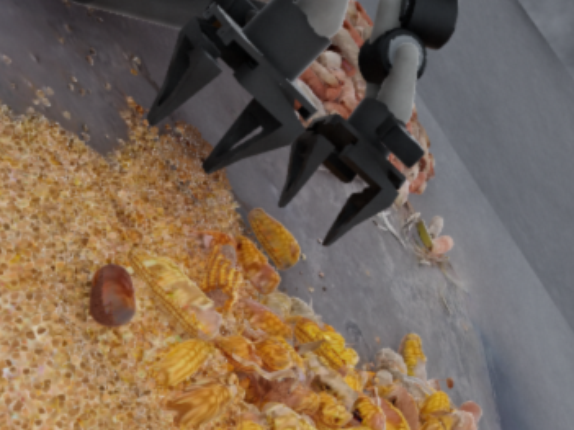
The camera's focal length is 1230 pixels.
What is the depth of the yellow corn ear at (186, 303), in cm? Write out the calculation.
Real span ~ 10.7 cm
Edge pixels: (135, 251), (217, 334)
Span in the image = sqrt((217 - 135)**2 + (334 - 251)**2) = 117 px
Depth = focal length * real span / span in the image = 1230 * 10.7 / 117 = 112.5 cm
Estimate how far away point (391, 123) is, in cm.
117.0
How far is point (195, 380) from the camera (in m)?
1.110
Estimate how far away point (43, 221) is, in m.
1.021
